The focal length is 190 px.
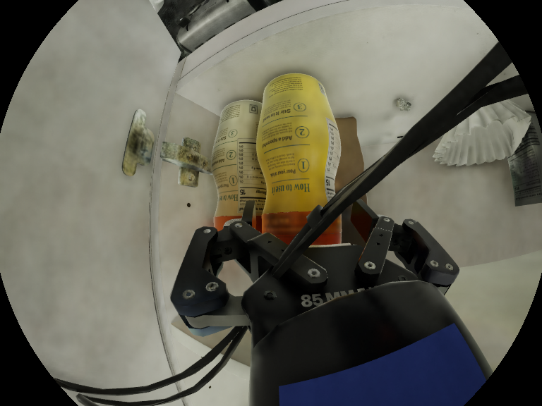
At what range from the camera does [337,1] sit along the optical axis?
0.290ft

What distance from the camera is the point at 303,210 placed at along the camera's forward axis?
143 millimetres

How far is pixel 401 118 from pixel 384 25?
17.9 cm

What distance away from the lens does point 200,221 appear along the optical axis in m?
0.21

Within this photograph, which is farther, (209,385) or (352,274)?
(209,385)

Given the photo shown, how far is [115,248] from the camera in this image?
110 mm

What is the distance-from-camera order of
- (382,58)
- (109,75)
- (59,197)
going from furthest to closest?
(382,58), (109,75), (59,197)

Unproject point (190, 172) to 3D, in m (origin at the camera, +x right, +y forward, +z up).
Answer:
(-0.088, 0.197, 0.034)

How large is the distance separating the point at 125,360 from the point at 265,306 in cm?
14.9

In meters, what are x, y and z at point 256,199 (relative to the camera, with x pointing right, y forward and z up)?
(-0.015, 0.199, 0.004)

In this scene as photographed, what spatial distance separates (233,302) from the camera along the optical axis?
0.07 metres

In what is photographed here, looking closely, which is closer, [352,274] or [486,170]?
[352,274]

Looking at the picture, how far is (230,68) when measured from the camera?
0.510ft

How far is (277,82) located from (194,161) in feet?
0.39

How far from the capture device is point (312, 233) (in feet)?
0.21

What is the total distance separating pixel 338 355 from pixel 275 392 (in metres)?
0.02

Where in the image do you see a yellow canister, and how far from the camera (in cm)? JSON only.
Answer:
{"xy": [302, 114], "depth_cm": 14.7}

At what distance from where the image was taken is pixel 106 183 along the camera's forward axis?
4.10 inches
